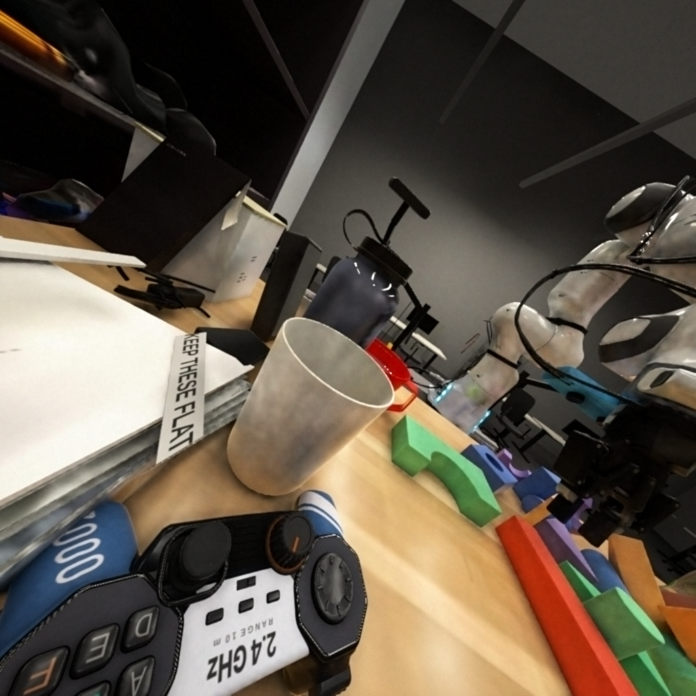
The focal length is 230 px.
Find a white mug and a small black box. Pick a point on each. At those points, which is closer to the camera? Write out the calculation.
White mug: pixel (305, 409), depth ≈ 13.5 cm
Small black box: pixel (279, 296), depth ≈ 32.2 cm
Depths: 13.5 < 32.2
Answer: white mug
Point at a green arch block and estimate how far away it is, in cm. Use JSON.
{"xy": [469, 496], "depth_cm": 30.9}
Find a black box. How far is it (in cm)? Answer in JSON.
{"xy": [185, 198], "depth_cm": 27.6}
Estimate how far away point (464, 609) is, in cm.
20.2
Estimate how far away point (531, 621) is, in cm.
23.5
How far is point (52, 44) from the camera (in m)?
0.422
